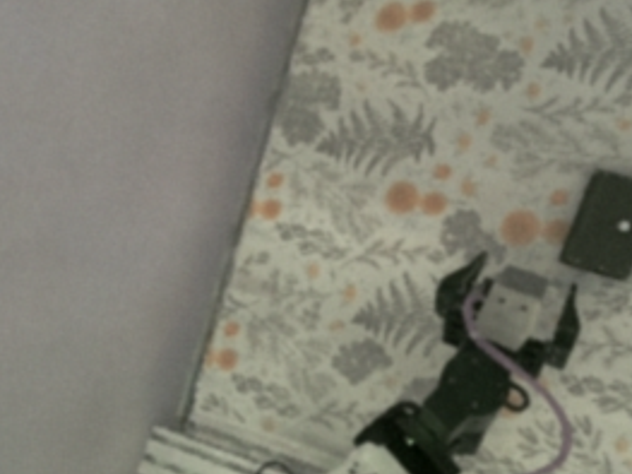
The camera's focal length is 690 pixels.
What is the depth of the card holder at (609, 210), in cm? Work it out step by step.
Physical span ≈ 10.9 cm
Edge pixels: (598, 273), (627, 175)
Span in pixels = sqrt((627 - 598)^2 + (273 - 175)^2) = 102 px
Depth = focal length * physical span / span in pixels = 690 * 10.9 / 102 = 73.7 cm
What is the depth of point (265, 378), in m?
0.886
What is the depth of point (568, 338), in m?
0.653
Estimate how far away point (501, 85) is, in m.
0.823
